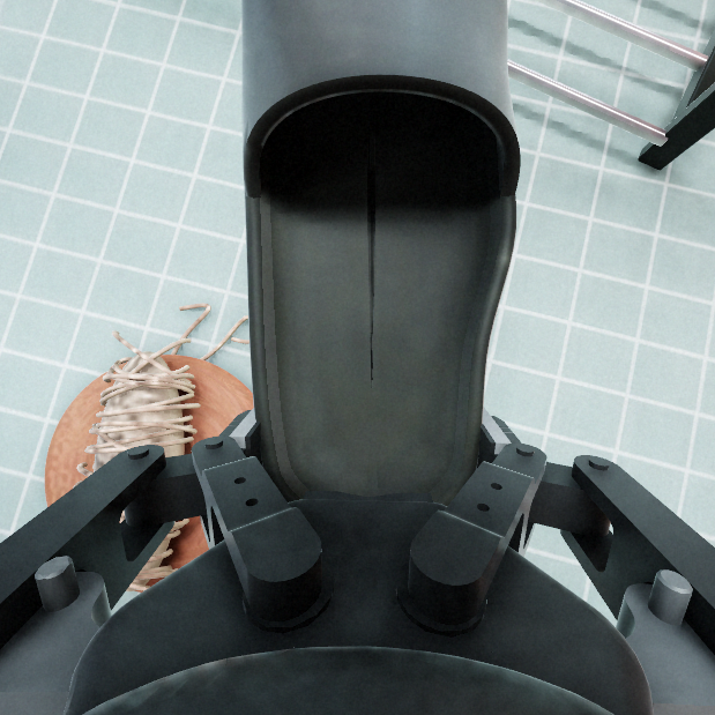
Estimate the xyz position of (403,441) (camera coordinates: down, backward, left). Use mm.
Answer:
(33, -132, -19)

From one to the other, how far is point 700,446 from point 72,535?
325mm

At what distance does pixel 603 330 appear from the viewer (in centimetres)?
23.3

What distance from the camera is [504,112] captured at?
103 millimetres

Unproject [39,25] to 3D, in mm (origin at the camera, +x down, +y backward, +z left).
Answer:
(-245, -288, 234)

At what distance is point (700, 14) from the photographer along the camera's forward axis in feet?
0.835

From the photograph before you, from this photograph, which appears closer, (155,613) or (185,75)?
(155,613)

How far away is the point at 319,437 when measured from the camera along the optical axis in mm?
133

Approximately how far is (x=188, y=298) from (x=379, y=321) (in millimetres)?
175

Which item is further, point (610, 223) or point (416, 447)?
point (610, 223)

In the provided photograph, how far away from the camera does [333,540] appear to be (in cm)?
6.9

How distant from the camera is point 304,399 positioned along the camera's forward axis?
0.134 metres

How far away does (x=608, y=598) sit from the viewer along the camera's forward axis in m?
0.077

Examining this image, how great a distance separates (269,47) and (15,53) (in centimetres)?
31.1

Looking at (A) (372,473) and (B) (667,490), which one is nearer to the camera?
(A) (372,473)

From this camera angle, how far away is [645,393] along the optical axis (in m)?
0.226

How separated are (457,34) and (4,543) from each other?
167 millimetres
